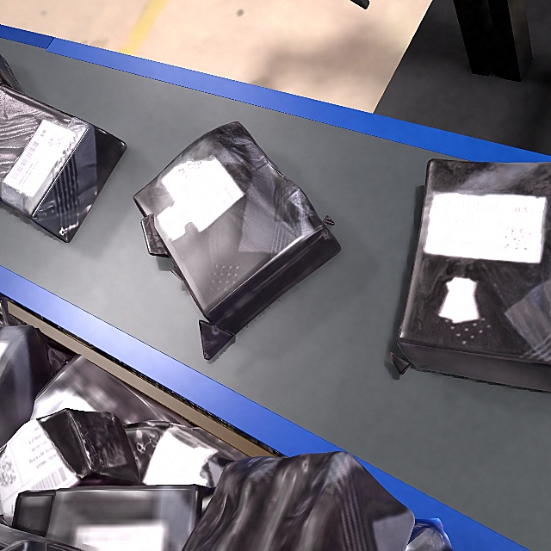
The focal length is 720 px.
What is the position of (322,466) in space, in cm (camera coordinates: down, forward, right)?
(23.9, 90.4, 5.9)

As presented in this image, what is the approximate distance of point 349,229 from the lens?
1.216m

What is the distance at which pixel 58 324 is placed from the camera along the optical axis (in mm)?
1389

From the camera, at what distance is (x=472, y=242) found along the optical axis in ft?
3.252

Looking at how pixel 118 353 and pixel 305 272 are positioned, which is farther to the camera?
pixel 118 353

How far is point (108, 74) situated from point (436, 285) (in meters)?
0.992

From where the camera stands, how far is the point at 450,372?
1023 mm

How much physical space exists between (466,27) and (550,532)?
137.4 cm

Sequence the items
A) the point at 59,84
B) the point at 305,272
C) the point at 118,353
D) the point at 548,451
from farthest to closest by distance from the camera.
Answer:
the point at 59,84 > the point at 118,353 > the point at 305,272 > the point at 548,451

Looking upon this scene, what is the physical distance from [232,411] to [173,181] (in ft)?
1.348

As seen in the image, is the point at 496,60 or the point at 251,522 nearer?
the point at 251,522

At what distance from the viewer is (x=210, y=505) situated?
1004mm

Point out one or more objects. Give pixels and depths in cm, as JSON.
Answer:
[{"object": "bulky black grey parcel", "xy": [252, 206], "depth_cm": 118.1}, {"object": "boxy black grey parcel", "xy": [65, 177], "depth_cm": 139.6}]

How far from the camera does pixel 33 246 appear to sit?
59.12 inches

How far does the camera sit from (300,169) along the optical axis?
1307 millimetres

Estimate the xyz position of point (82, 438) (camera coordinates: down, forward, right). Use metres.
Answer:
(0.257, 1.138, -0.305)

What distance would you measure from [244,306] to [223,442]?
0.231 m

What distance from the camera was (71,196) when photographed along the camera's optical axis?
4.660 feet
